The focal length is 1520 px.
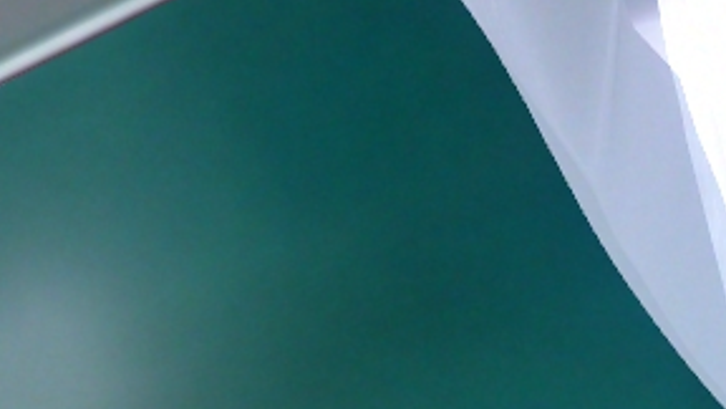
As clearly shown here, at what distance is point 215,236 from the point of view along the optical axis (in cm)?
27.7

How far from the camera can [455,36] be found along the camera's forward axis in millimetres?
276

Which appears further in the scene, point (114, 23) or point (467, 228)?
point (114, 23)

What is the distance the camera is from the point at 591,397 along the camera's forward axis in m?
0.252

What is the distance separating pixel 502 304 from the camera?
26.0 cm

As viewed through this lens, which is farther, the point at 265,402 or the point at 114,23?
the point at 114,23

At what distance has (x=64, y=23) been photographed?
296 mm

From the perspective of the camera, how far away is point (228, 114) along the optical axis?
0.283m

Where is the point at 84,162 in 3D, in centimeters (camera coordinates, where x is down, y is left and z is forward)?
(-0.8, 5.3, 28.8)

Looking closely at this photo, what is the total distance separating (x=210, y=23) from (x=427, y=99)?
0.046 m

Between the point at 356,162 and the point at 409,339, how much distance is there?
3.4 centimetres

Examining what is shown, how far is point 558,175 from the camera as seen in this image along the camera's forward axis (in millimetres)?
264

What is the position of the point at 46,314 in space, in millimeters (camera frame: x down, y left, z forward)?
(20, 59, 281)

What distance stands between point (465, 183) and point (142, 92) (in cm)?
6.6

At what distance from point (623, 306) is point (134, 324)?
0.288 ft

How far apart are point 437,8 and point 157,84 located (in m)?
0.055

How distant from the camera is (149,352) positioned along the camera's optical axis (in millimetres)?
274

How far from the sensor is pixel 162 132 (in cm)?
28.5

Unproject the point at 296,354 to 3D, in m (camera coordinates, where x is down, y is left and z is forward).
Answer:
(0.026, 0.012, 0.267)

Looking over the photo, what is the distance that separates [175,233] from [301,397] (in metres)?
0.040
